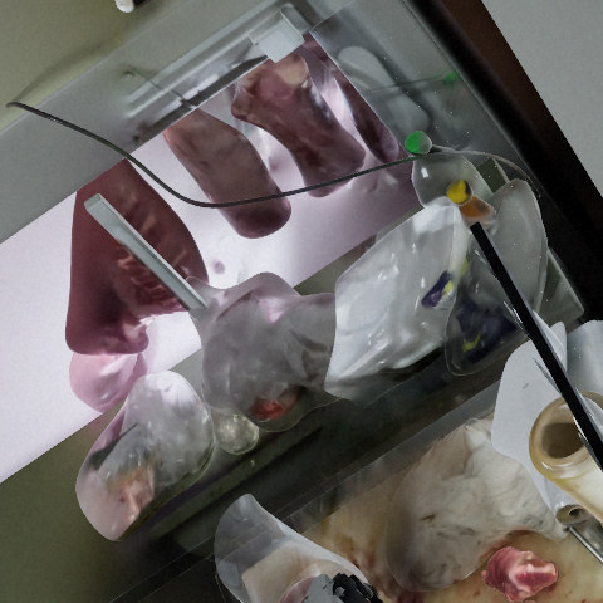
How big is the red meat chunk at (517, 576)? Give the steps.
Actual size ≈ 6.9 cm
Edges: (505, 596), (533, 552)
Size in pixels = sqrt((533 - 505)^2 + (596 - 552)^2) = 52 px
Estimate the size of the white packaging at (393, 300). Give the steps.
Actual size ≈ 28.4 cm
Edges: (371, 403), (412, 216)
Size in pixels = sqrt((412 - 371)^2 + (403 - 216)^2) = 191 px
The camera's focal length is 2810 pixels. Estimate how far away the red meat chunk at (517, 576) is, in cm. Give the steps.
Distance = focal length * actual size / size in pixels = 2810 * 6.9 / 52 = 372.9 cm
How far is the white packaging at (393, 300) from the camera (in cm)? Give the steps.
Distance = focal length * actual size / size in pixels = 2810 * 28.4 / 191 = 417.8 cm
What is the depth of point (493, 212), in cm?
412.5
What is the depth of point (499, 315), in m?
4.06
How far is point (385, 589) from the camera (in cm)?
384.6
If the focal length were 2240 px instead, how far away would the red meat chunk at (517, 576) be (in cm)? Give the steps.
Distance = focal length * actual size / size in pixels = 2240 * 6.9 / 52 = 297.2 cm
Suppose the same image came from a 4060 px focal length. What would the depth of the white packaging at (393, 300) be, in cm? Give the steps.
Distance = focal length * actual size / size in pixels = 4060 * 28.4 / 191 = 603.7 cm
